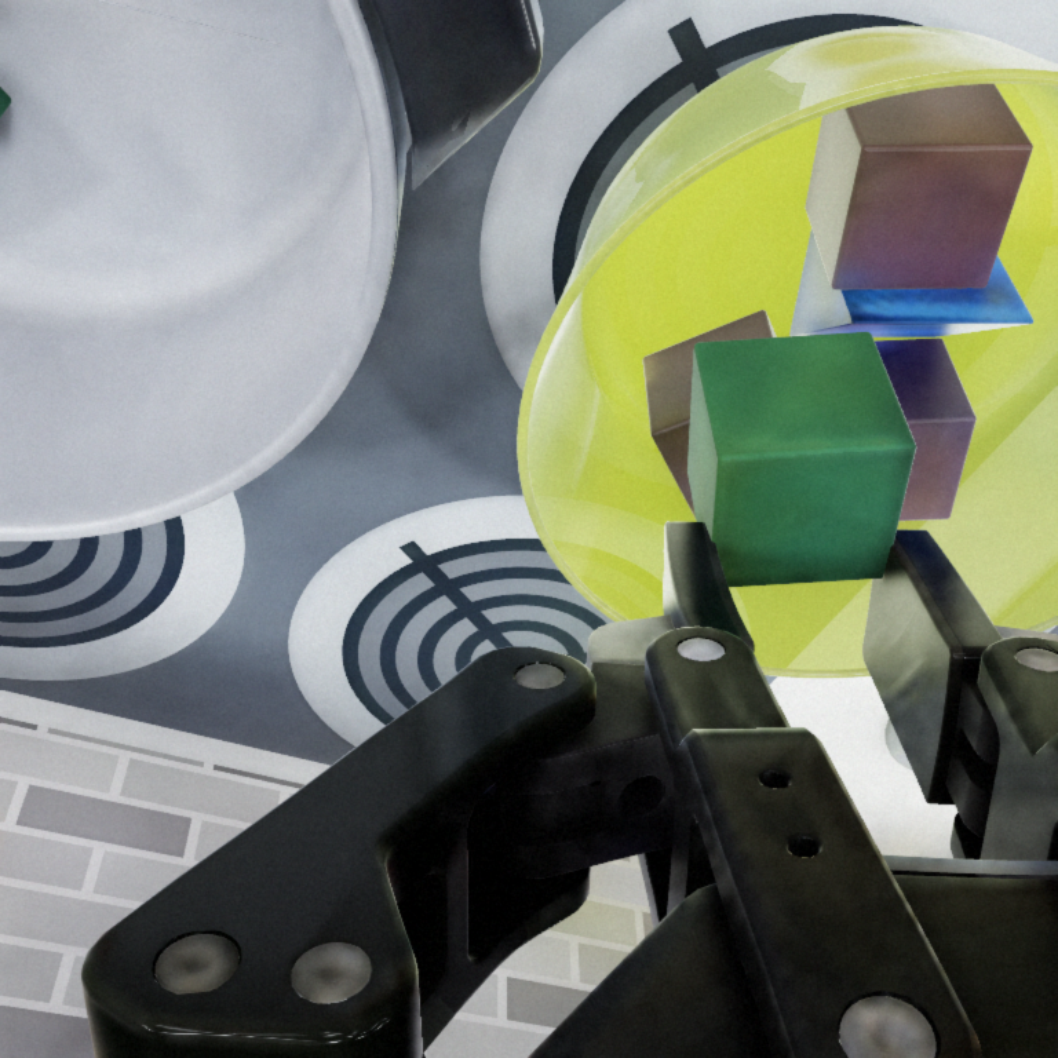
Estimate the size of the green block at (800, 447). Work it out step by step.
Actual span ≈ 3.5 cm
Endpoints: (794, 336), (809, 582)
Span in pixels = √((809 − 794)² + (582 − 336)²) = 246 px
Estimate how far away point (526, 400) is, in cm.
17.5
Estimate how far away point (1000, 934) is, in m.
0.09
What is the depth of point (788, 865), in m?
0.08
